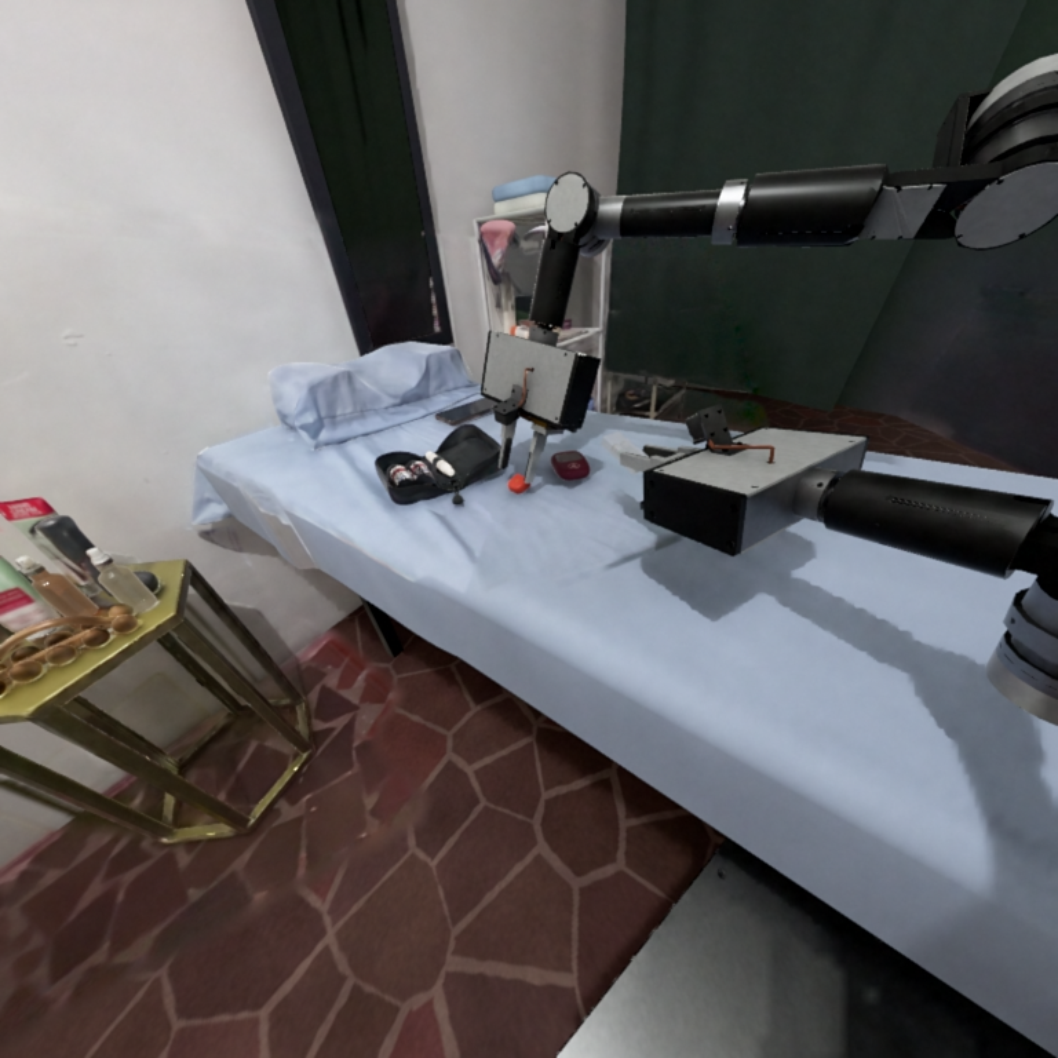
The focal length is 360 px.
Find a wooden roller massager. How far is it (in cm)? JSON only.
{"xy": [26, 663], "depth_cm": 53.4}
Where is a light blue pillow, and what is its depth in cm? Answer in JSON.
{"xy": [325, 407], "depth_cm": 70.5}
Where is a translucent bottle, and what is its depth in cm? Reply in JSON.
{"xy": [109, 579], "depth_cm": 60.2}
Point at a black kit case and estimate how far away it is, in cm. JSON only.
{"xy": [484, 451], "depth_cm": 62.1}
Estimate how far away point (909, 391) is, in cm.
145.8
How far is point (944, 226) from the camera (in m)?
0.29
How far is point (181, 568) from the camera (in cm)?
73.9
